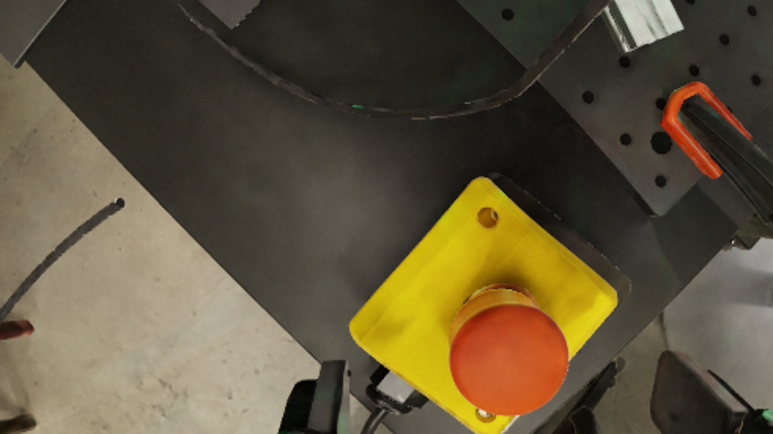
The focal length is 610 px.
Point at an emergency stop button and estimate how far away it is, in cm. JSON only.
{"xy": [487, 367], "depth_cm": 17.6}
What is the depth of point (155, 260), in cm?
111.9
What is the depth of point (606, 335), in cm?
27.5
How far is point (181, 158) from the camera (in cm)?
27.0
